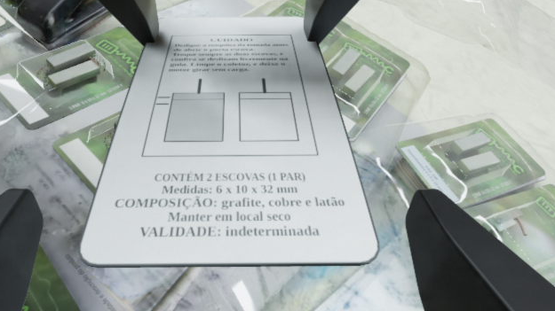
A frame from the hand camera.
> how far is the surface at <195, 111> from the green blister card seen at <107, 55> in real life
22.0 centimetres
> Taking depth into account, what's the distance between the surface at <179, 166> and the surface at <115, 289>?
13.7 centimetres
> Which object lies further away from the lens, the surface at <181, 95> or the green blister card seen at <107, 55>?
the green blister card seen at <107, 55>
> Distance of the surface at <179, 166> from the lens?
9.4 centimetres
